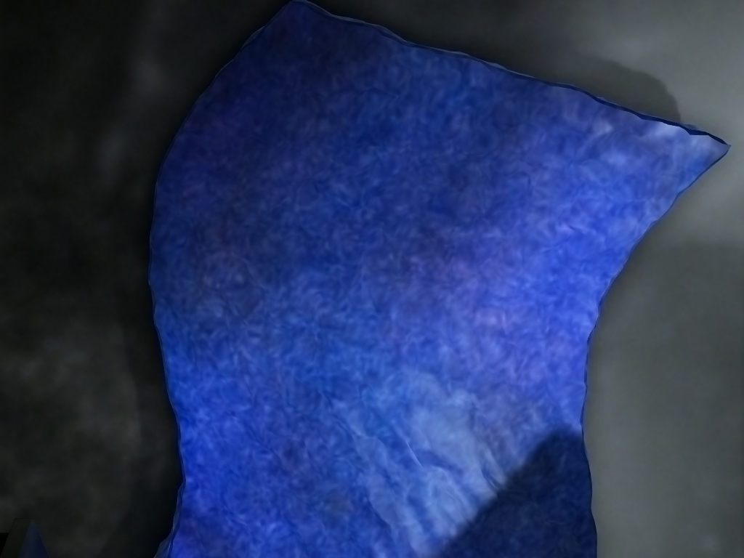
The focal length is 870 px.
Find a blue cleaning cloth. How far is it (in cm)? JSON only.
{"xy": [386, 408], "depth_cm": 12.7}
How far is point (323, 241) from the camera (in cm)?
12.3
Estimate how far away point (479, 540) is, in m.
0.132
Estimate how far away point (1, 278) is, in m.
0.146
